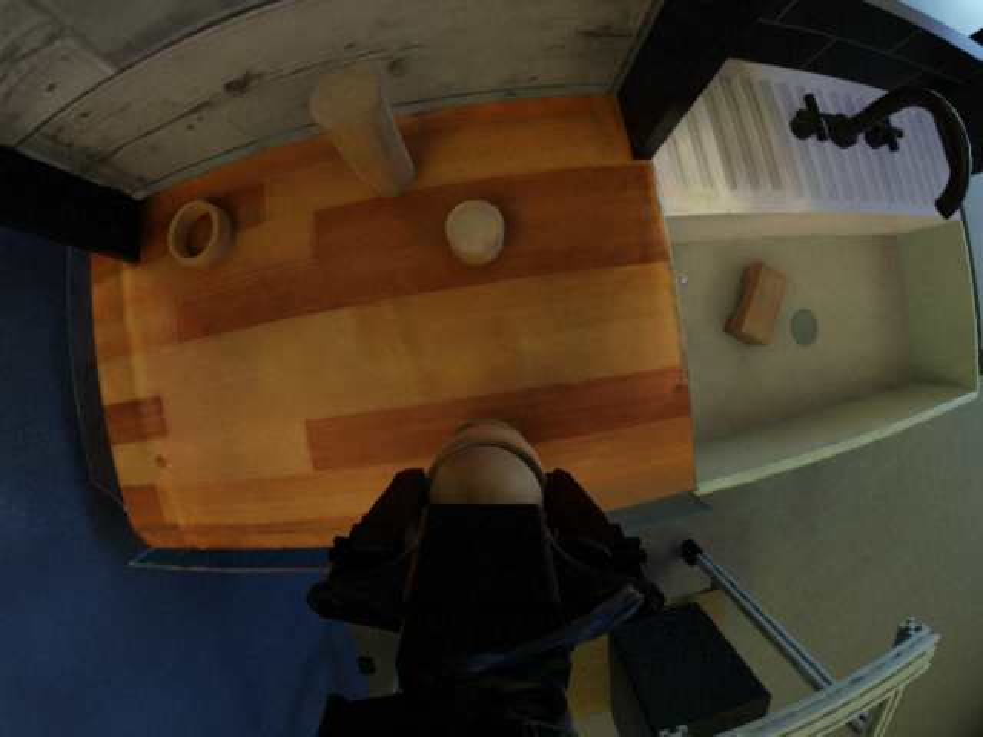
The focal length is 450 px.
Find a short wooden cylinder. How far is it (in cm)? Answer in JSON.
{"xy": [475, 240], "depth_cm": 21.2}
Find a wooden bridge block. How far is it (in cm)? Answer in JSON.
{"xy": [761, 317], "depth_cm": 30.7}
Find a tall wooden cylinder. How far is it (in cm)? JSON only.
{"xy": [352, 92], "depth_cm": 14.9}
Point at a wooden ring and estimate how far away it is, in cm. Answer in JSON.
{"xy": [221, 241], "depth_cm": 23.1}
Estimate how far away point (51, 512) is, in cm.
22.0
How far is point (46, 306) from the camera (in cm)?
24.2
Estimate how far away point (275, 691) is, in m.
0.460
